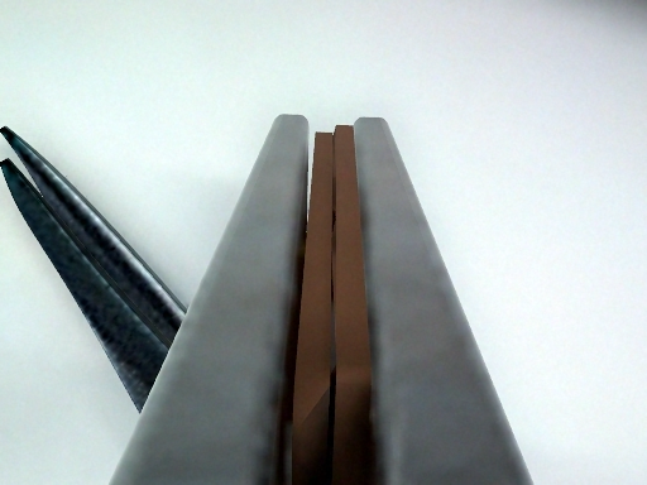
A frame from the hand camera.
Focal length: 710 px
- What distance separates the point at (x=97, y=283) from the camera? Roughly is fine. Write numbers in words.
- Ten centimetres.
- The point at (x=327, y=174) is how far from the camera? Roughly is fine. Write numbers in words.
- Seven centimetres.
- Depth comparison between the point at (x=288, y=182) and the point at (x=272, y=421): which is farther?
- The point at (x=288, y=182).
